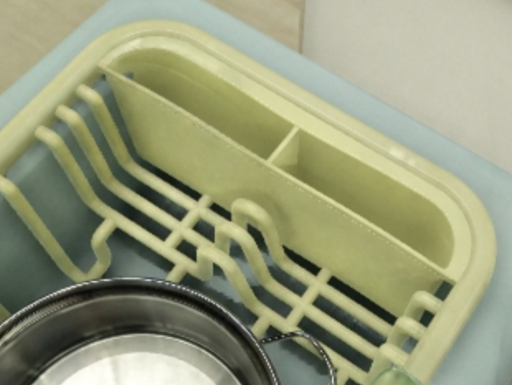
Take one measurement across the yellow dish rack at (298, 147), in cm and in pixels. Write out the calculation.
True span: about 14.3 cm
Edge pixels: (23, 109), (478, 302)
Span in pixels = sqrt((478 - 23)^2 + (302 - 109)^2) = 494 px
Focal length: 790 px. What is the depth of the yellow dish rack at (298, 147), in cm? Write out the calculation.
Distance = focal length * true span / span in pixels = 790 * 14.3 / 494 = 22.9 cm
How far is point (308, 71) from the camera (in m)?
0.256
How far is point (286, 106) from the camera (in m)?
0.241
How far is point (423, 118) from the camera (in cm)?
36.8
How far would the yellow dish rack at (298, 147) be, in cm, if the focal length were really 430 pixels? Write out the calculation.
Distance = focal length * true span / span in pixels = 430 * 14.3 / 494 = 12.4 cm
